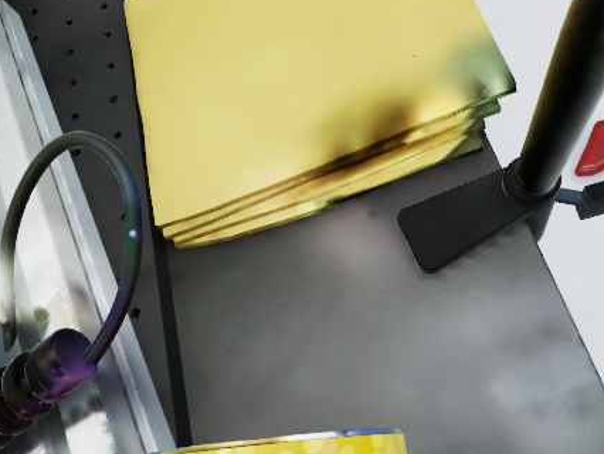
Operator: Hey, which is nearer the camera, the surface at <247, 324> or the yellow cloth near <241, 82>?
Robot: The surface at <247, 324>.
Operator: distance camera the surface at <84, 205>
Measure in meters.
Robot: Approximately 0.251 m.
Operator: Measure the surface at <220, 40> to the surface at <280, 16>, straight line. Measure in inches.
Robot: Approximately 1.3 in.
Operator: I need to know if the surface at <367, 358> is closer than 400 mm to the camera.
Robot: Yes.
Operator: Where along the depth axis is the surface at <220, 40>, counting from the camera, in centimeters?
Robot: Approximately 27.0 cm.
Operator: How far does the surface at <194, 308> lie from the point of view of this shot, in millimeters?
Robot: Approximately 231 mm.
